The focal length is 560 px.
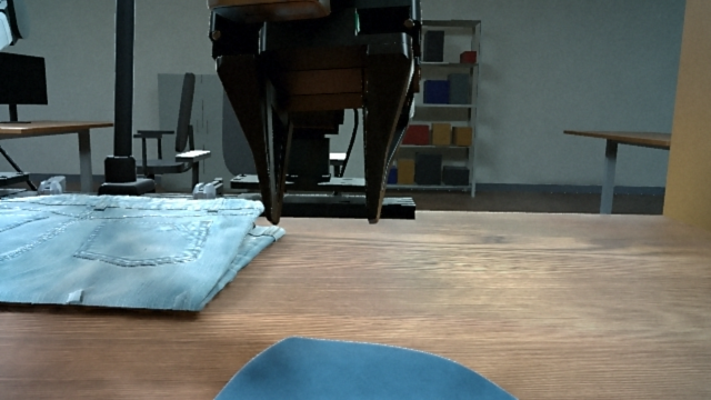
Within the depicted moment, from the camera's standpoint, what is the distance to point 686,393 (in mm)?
296

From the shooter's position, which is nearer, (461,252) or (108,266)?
(108,266)

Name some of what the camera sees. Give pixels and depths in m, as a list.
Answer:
- light blue denim shorts (179, 271): 0.432 m

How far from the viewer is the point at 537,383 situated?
0.304 m

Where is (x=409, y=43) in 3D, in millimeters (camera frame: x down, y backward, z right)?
(-70, -251, 24)

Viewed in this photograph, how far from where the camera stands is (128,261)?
0.445m

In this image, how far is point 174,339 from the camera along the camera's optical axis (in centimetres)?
35.2

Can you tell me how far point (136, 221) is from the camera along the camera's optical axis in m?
0.552

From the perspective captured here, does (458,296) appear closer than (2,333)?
No

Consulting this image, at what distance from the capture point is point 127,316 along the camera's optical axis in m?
0.389

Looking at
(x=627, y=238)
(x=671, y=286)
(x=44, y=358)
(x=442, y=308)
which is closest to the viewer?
(x=44, y=358)

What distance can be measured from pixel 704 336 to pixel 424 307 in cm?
18.8

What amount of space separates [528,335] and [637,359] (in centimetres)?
6.5

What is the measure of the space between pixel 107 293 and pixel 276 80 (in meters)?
0.218

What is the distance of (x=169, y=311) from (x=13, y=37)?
0.780 metres

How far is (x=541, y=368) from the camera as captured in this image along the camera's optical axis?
12.68 inches

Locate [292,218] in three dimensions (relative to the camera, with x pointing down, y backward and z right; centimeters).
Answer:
(2.4, -74.5, -8.4)

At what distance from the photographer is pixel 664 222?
76.4 cm
